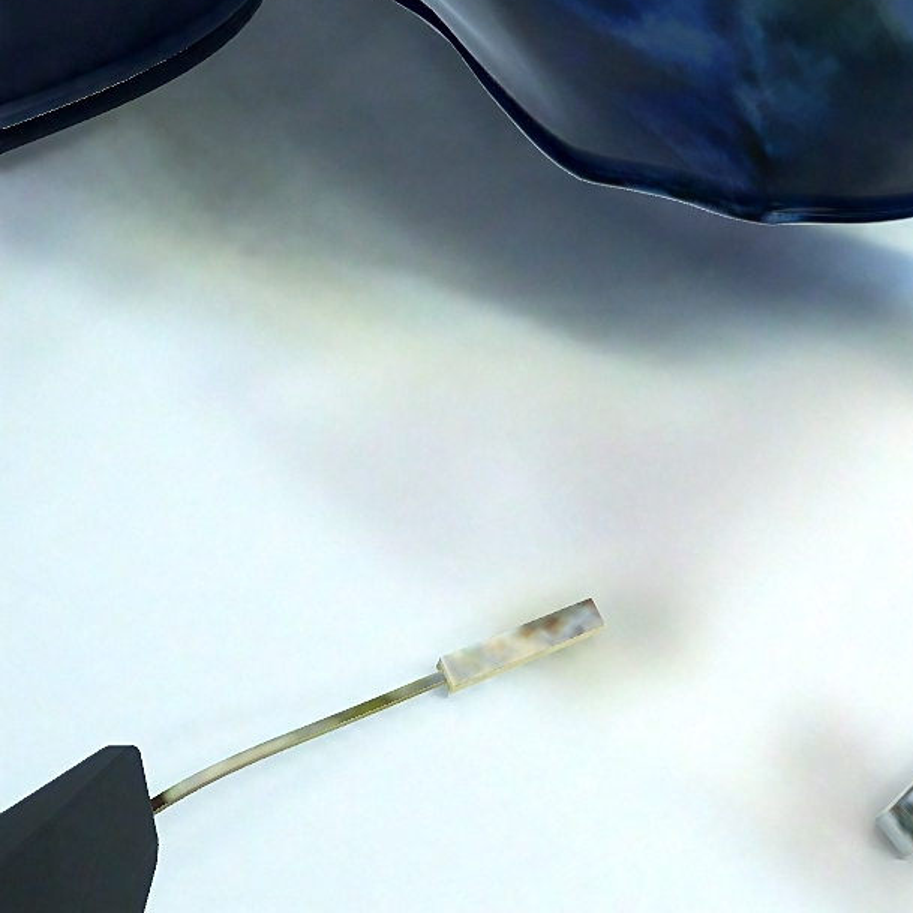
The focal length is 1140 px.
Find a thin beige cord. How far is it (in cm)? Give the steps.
Position in the image: (510, 651)
Endpoints: (162, 791), (599, 612)
Size in pixels = √((599 − 162)² + (791 − 612)²) = 472 px
Physical size ≈ 12.2 cm
Depth = focal length × physical size ÷ size in pixels = 1140 × 12.2 ÷ 472 = 29.5 cm
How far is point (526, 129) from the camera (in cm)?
37.2
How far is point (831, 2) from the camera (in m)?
0.273
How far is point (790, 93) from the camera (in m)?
0.294
